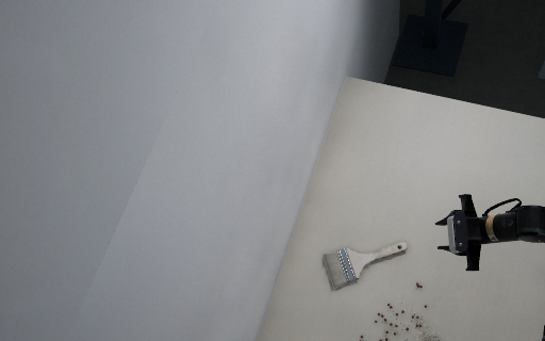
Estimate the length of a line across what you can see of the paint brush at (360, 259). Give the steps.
Real size: about 23.5 cm
Opposite edges: (327, 271), (407, 245)
Apparent size = sqrt((407 - 327)^2 + (271 - 245)^2) = 84 px
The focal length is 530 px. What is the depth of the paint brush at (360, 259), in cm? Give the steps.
Depth = focal length * real size / apparent size = 530 * 23.5 / 84 = 148.3 cm
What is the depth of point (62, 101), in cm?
54.1
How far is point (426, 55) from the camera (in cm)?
253.0
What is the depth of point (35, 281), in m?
0.57
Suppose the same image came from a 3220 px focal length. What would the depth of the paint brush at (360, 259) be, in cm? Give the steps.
Depth = focal length * real size / apparent size = 3220 * 23.5 / 84 = 900.8 cm
